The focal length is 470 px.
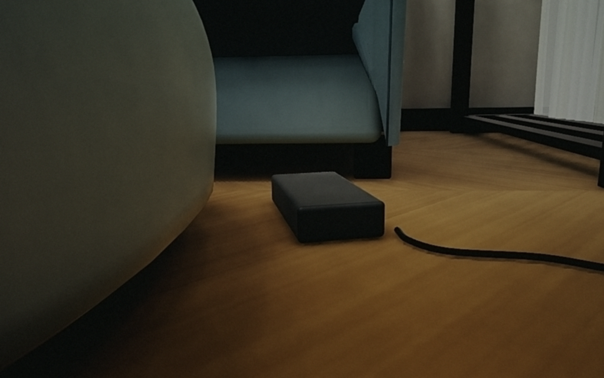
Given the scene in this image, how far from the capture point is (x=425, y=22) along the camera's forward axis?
48.76 inches

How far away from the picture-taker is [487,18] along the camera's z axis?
4.016ft

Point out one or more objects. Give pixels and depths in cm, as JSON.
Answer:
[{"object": "power brick", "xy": [306, 216], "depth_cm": 36.2}]

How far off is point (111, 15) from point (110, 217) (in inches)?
2.66

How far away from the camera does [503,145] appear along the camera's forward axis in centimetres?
95.2

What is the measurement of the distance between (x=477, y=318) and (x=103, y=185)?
0.642 feet

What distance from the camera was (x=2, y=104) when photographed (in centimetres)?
11.4

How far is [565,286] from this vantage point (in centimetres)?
28.4

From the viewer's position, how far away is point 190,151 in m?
0.239

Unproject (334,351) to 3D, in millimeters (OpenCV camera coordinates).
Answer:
(15, 76, 217)

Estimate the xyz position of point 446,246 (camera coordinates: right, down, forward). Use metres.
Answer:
(0.111, 0.044, 0.357)

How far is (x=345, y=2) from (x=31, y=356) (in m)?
0.470

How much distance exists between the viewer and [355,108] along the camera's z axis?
581 millimetres

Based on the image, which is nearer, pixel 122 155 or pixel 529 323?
pixel 122 155

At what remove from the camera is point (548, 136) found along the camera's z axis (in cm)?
72.6

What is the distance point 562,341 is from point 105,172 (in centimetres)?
21.6

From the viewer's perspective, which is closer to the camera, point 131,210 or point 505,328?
point 131,210

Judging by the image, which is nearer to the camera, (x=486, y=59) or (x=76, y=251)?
(x=76, y=251)
